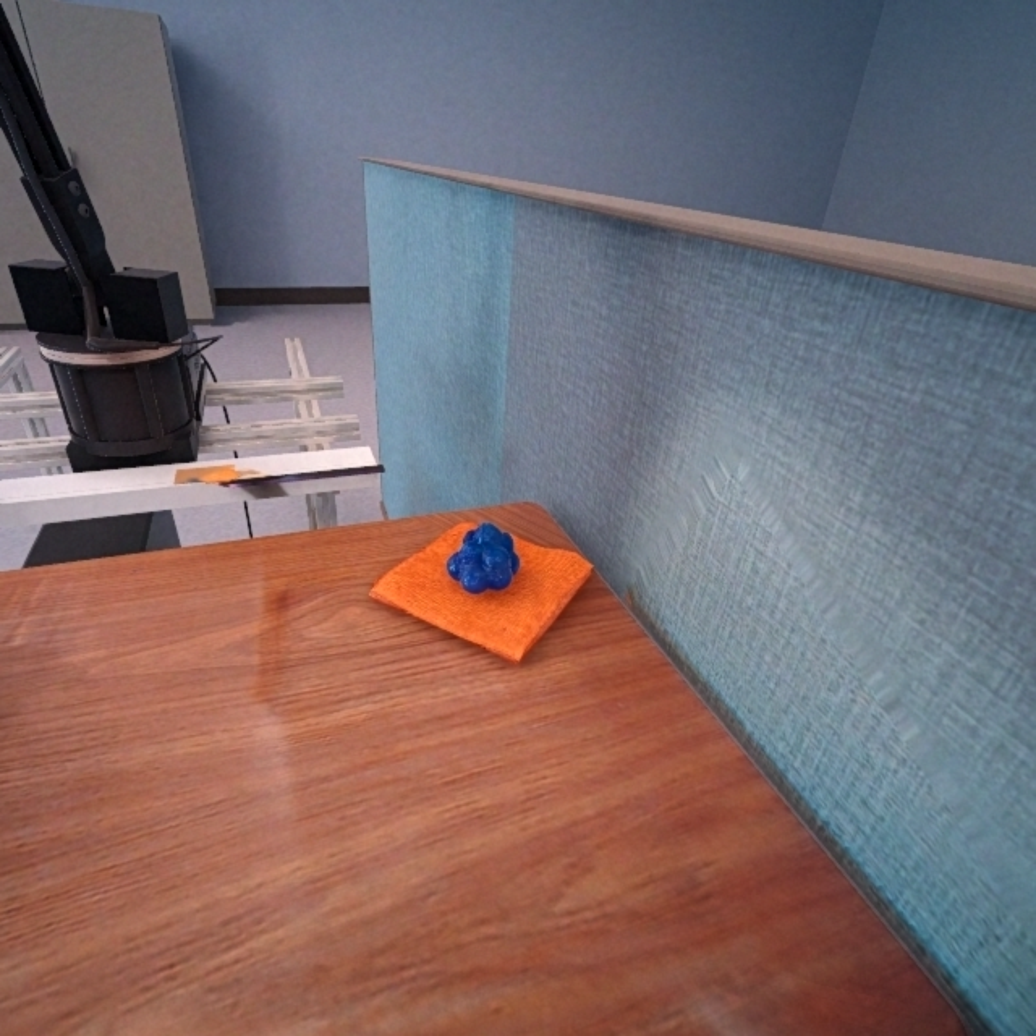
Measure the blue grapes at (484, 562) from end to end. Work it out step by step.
Physical span ~ 4.5 cm
Opposite edges: (466, 590), (506, 532)
Apparent span = sqrt((506 - 466)**2 + (590 - 532)**2) = 70 px
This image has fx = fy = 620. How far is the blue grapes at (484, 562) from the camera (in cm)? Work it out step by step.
Depth = focal length * physical span / apparent span = 620 * 4.5 / 70 = 39.9 cm
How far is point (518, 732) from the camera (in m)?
0.304
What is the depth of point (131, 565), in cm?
40.1
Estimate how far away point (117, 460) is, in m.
0.497
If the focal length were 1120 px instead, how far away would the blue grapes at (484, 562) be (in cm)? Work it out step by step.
Depth = focal length * physical span / apparent span = 1120 * 4.5 / 70 = 72.0 cm
